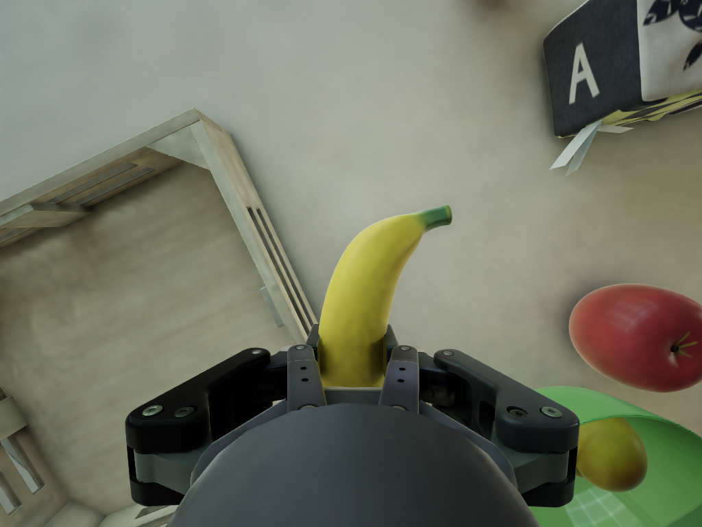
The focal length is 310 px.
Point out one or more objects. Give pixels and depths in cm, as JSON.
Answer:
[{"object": "yellow banana", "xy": [350, 349], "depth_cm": 15.5}, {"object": "red apple", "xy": [663, 348], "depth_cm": 19.8}]

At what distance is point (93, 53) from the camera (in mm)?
248

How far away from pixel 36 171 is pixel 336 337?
0.992 feet

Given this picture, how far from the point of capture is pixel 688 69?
0.561 ft

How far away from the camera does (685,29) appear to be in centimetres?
16.6

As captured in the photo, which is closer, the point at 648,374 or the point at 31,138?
the point at 648,374

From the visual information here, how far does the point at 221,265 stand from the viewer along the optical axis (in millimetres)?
264

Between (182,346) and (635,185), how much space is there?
40.8cm

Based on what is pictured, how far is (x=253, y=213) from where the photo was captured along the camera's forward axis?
0.229 meters

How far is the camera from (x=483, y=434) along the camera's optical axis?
0.115m

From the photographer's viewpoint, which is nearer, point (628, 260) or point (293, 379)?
point (293, 379)

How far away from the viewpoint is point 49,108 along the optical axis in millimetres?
255

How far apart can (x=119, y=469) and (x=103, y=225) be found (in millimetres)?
228

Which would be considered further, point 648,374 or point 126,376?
point 126,376

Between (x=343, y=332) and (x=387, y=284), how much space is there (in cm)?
3.3

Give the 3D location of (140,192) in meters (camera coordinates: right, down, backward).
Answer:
(-0.175, -0.059, -0.257)

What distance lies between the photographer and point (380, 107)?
0.819 ft

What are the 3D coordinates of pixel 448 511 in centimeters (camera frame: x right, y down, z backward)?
(1.2, 3.0, -3.7)
